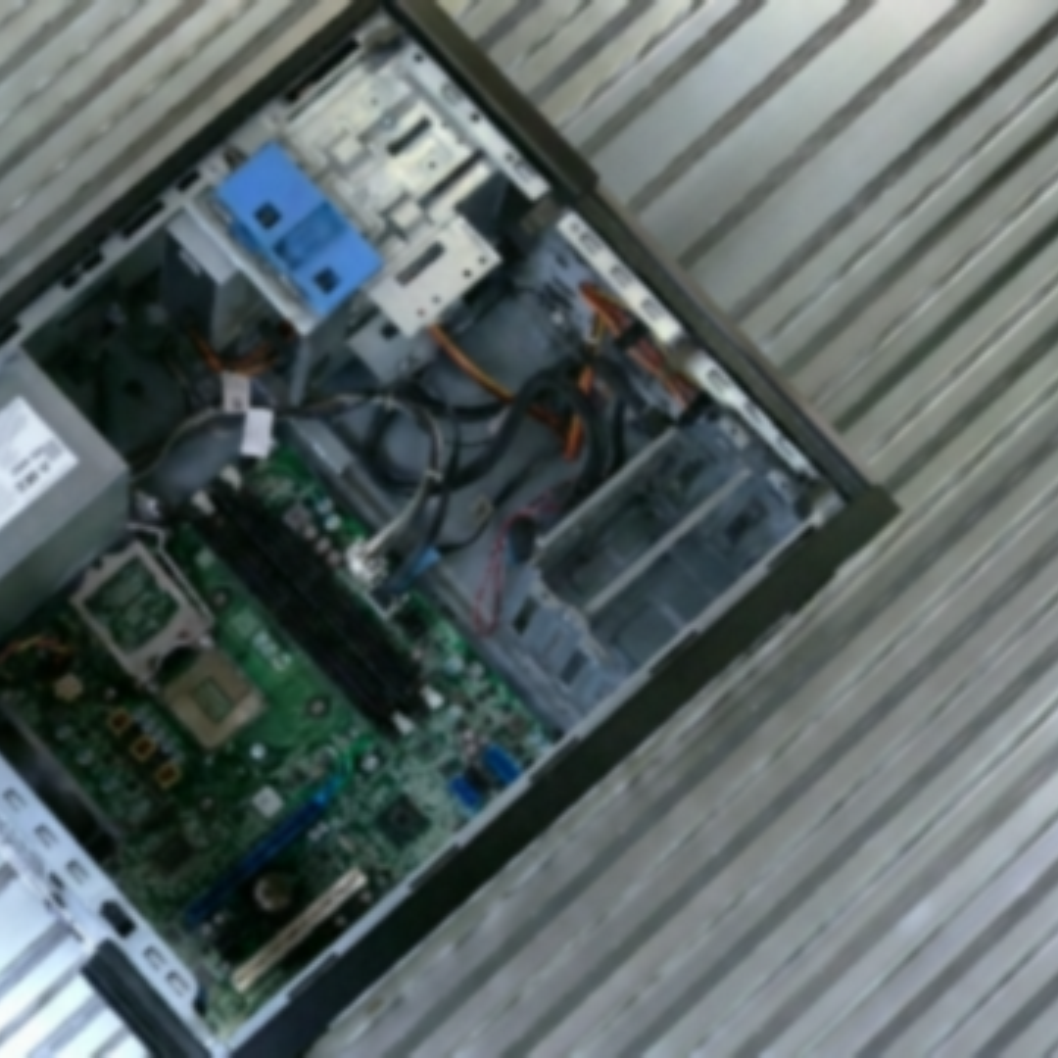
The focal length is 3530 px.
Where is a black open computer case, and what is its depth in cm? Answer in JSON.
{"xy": [198, 727], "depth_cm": 179.7}
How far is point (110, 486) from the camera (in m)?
1.68
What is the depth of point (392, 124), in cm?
171.4
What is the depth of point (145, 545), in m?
1.82
